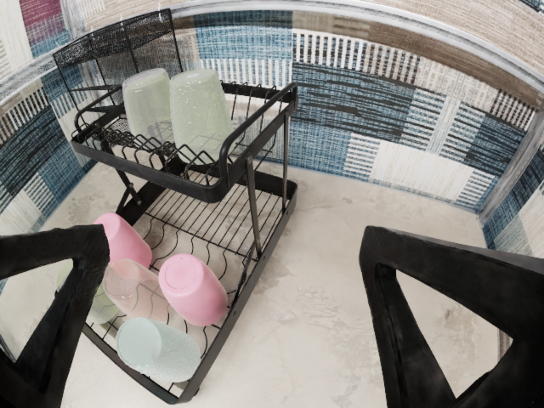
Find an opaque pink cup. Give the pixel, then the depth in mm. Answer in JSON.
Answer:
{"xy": [178, 285], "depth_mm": 252}

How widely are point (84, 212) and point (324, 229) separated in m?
0.581

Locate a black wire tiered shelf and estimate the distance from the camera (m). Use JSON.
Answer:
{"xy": [129, 46], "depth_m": 0.293}

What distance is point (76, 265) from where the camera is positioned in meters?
0.063

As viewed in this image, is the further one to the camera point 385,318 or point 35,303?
point 35,303

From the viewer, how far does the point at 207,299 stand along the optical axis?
271mm

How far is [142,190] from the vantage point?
438mm

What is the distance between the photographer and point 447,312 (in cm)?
32.6

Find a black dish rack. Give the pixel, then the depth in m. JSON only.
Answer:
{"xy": [143, 200], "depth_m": 0.447}

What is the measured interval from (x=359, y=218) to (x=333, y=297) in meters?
0.181

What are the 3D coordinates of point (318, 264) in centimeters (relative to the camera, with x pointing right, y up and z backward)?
(8.0, -10.6, -40.8)

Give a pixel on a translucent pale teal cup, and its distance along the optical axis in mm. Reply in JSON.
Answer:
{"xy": [144, 348], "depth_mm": 192}

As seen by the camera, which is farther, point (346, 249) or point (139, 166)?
point (346, 249)

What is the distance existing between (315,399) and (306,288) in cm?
18.2

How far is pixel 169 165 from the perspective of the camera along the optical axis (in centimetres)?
49.2

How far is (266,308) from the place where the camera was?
0.358m

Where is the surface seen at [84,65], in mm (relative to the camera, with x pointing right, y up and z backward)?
(-569, 422, -496)

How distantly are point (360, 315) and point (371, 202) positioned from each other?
0.827 ft

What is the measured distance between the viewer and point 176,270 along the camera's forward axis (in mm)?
264

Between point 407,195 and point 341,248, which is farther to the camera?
point 407,195

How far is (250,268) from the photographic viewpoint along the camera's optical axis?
406 millimetres
